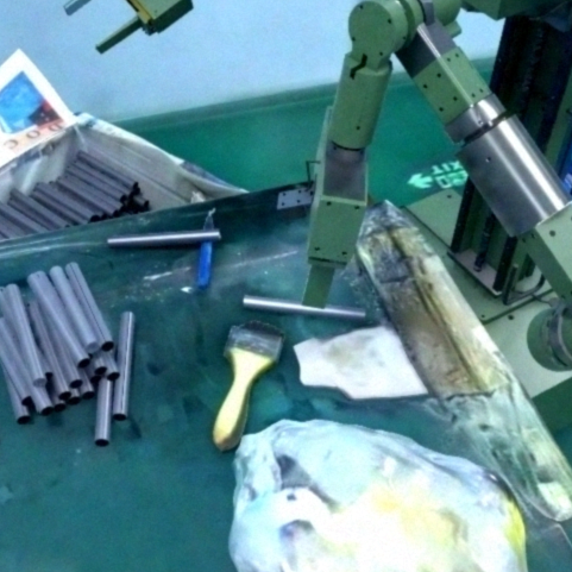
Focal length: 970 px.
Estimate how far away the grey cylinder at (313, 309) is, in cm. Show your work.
Actual size ~ 13.9 cm
Opposite edges: (243, 301), (365, 315)
Size in the image = sqrt((365 - 243)**2 + (315 - 301)**2) = 123 px
Distance from the camera = focal length * actual size / size in the image = 970 * 13.9 / 123 = 109.6 cm
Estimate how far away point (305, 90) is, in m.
2.71
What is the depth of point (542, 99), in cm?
154.7
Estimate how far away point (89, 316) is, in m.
1.06
